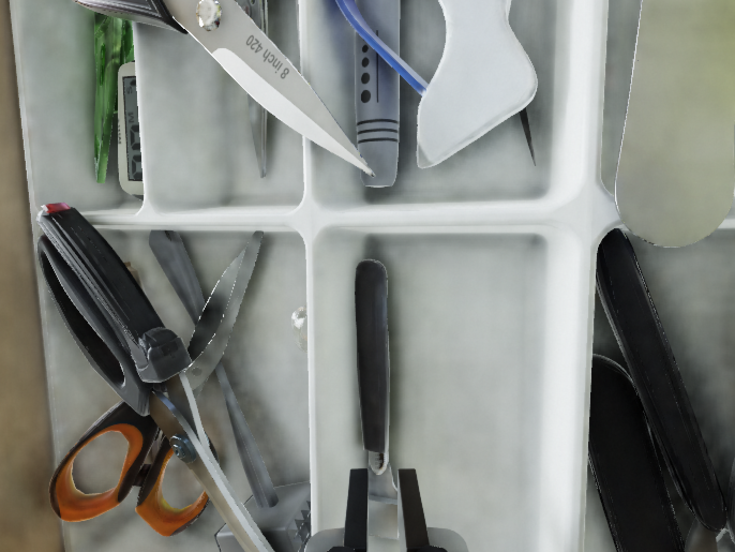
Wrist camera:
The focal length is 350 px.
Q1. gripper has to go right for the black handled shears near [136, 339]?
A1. no

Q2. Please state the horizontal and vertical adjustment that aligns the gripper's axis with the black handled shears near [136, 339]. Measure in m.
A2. To center the black handled shears near [136, 339] on the tool axis, the gripper moves 0.113 m to the left and 0.055 m up.

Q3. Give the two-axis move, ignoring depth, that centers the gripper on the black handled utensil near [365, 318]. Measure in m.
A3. 0.007 m to the left and 0.062 m up, then it's aligned.

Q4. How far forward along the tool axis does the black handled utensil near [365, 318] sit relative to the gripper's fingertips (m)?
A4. 0.032 m from the fingertips.

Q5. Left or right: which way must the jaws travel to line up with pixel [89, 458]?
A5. From what I can see, left.

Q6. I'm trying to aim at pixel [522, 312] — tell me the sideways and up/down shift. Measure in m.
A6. Needs 0.064 m to the right and 0.068 m up to point at pixel [522, 312].

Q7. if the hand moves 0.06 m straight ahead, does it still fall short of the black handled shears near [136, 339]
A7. no

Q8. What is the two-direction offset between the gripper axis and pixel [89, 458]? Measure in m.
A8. In the tool frame, pointing the fingers straight at pixel [89, 458] calls for a shift of 0.193 m to the left and 0.046 m down.

